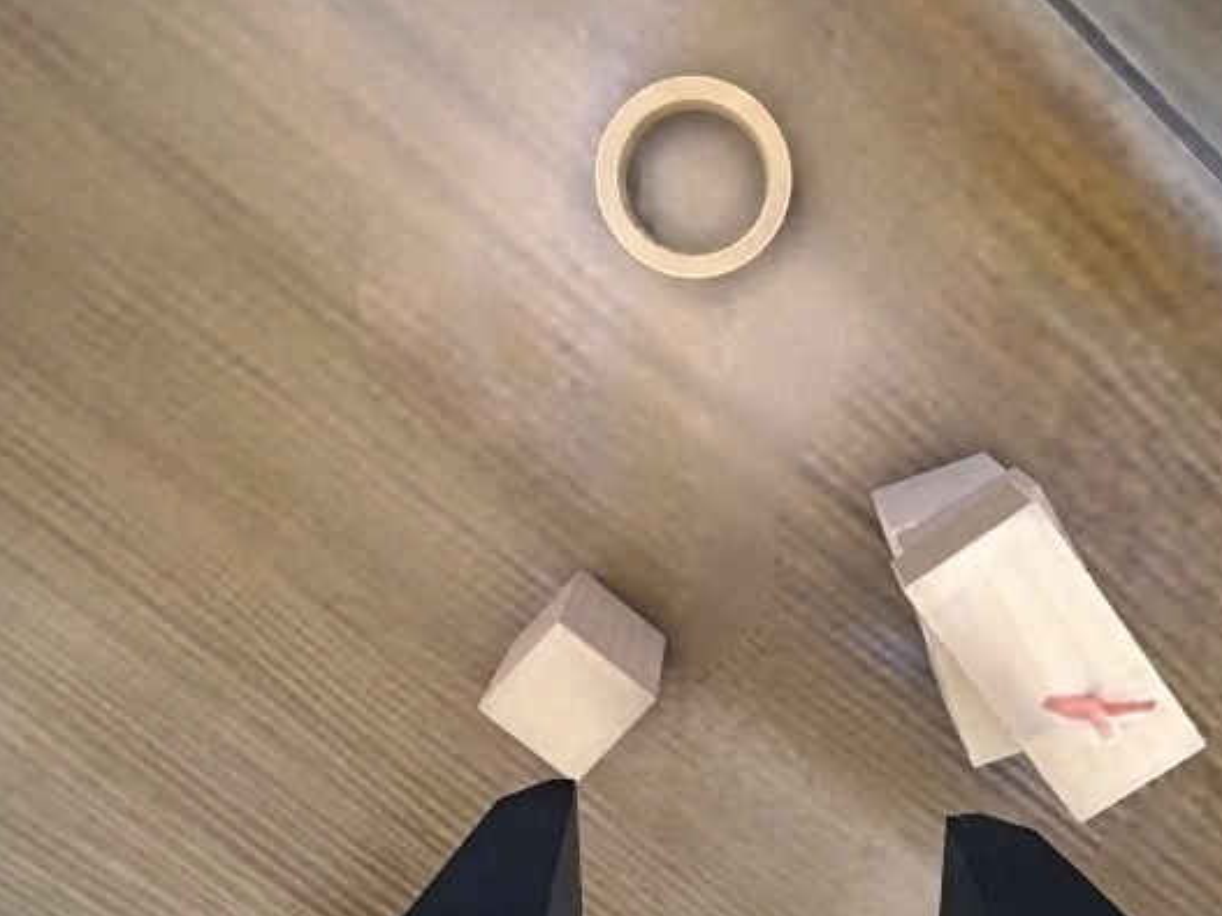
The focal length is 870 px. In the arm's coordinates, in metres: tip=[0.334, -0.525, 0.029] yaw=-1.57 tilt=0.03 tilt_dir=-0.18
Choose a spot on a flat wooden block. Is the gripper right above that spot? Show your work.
Flat wooden block: pixel (1023, 659)
Spot straight below the gripper: (749, 590)
Offset right in the image ~ 0.049 m
Offset up in the image ~ 0.011 m (measured parallel to the ground, though from here the point appears below the landing spot)
Image right, in the arm's axes = (cos(yaw), sin(yaw)) = (cos(-1.57), sin(-1.57)) = (0.001, -1.000)
Image up, in the arm's axes = (-sin(yaw), cos(yaw)) = (1.000, 0.001)
Move = offset right * image right + offset up * image up = 0.049 * (0.001, -1.000) + 0.011 * (1.000, 0.001) = (0.011, -0.049) m
Goal = tip + move = (0.334, -0.525) + (0.011, -0.049) = (0.345, -0.574) m
Length of the move = sqrt(0.011**2 + (-0.049)**2) = 0.050 m
Lined up (within 0.02 m)? 0.050 >= 0.02, so no
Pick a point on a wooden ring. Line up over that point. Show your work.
Wooden ring: pixel (615, 212)
Spot straight below the gripper: (749, 590)
Offset right in the image ~ -0.029 m
Offset up in the image ~ 0.092 m
Image right, in the arm's axes = (cos(yaw), sin(yaw)) = (cos(-1.57), sin(-1.57)) = (0.001, -1.000)
Image up, in the arm's axes = (-sin(yaw), cos(yaw)) = (1.000, 0.001)
Move = offset right * image right + offset up * image up = -0.029 * (0.001, -1.000) + 0.092 * (1.000, 0.001) = (0.092, 0.029) m
Goal = tip + move = (0.334, -0.525) + (0.092, 0.029) = (0.426, -0.496) m
Length of the move = sqrt(0.092**2 + 0.029**2) = 0.096 m
Lined up before the move (within 0.02 m)? 0.096 >= 0.02, so no
